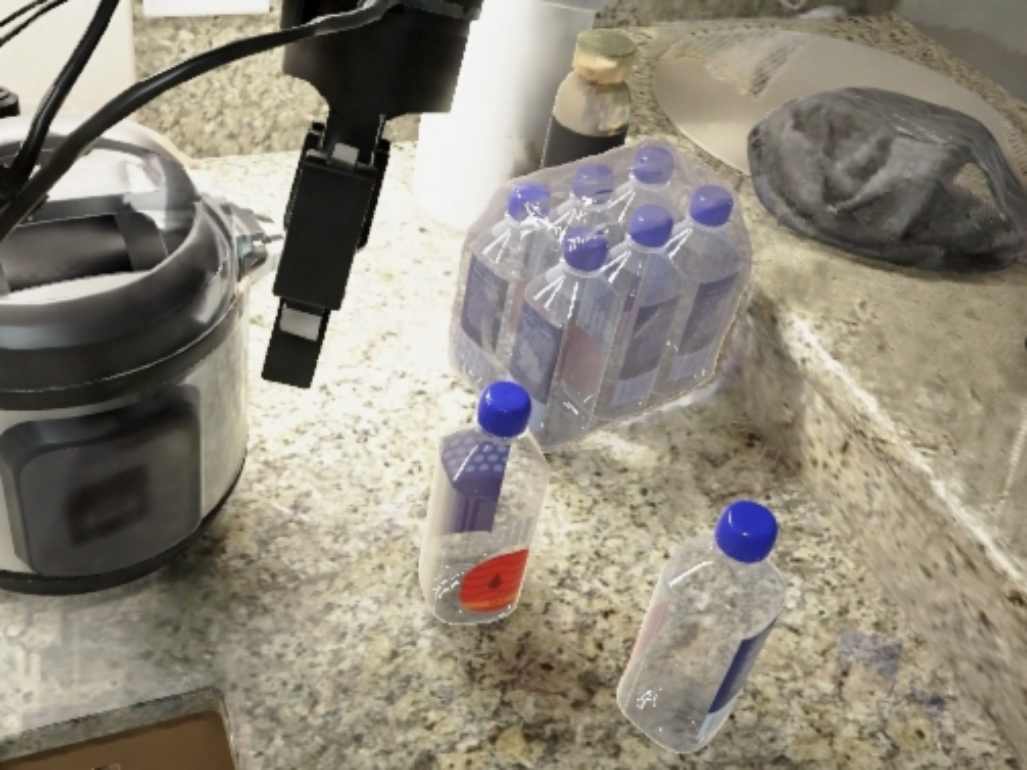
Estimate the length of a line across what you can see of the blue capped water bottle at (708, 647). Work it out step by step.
Real span ≈ 6.7 cm
Opposite edges: (645, 616), (751, 669)
Apparent span = √((751 - 645)² + (669 - 616)²) = 119 px
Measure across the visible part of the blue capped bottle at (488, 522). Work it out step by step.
Real span ≈ 7.1 cm
Opposite edges: (427, 512), (536, 530)
Apparent span = √((536 - 427)² + (530 - 512)²) = 110 px
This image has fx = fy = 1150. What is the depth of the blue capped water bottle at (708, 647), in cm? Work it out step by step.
Depth = focal length · real span / apparent span = 1150 · 6.7 / 119 = 64.7 cm
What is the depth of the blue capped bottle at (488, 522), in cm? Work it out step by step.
Depth = focal length · real span / apparent span = 1150 · 7.1 / 110 = 74.2 cm
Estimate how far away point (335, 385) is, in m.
0.93
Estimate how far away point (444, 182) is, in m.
1.09
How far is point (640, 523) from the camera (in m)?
0.85
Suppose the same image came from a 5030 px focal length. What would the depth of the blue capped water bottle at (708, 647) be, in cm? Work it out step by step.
Depth = focal length · real span / apparent span = 5030 · 6.7 / 119 = 283.2 cm
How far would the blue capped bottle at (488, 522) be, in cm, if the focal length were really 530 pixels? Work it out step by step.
Depth = focal length · real span / apparent span = 530 · 7.1 / 110 = 34.2 cm
